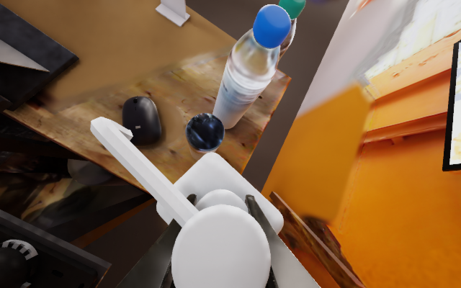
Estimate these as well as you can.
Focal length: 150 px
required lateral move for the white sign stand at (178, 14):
left
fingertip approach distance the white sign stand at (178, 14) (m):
0.39
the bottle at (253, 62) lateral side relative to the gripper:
right
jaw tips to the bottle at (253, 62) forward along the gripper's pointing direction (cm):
9
